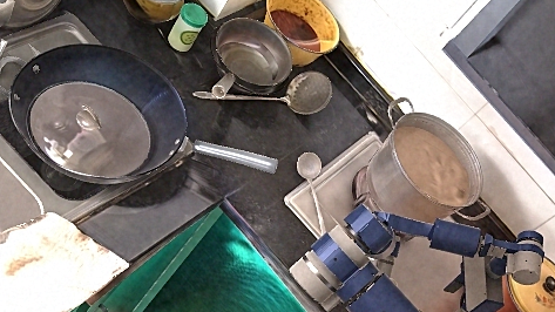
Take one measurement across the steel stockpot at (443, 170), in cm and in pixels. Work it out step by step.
Actual size ≈ 26.4 cm
Endpoints: (379, 148), (483, 184)
Size in the image = √((483 − 379)² + (184 − 148)²) = 110 px
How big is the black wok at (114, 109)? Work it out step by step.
Actual size ≈ 32.8 cm
Endpoints: (17, 129), (179, 96)
Size in the image = √((179 − 17)² + (129 − 96)²) = 165 px
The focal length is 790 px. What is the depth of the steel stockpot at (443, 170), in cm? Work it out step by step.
Distance = focal length × actual size / size in the image = 790 × 26.4 / 110 = 189.6 cm
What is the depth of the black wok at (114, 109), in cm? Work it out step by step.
Distance = focal length × actual size / size in the image = 790 × 32.8 / 165 = 157.0 cm
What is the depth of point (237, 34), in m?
1.90
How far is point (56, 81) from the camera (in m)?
1.64
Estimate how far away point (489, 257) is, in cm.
166.6
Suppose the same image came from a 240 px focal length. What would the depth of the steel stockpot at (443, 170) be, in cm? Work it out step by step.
Distance = focal length × actual size / size in the image = 240 × 26.4 / 110 = 57.6 cm
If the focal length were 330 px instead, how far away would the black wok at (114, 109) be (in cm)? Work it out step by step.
Distance = focal length × actual size / size in the image = 330 × 32.8 / 165 = 65.6 cm
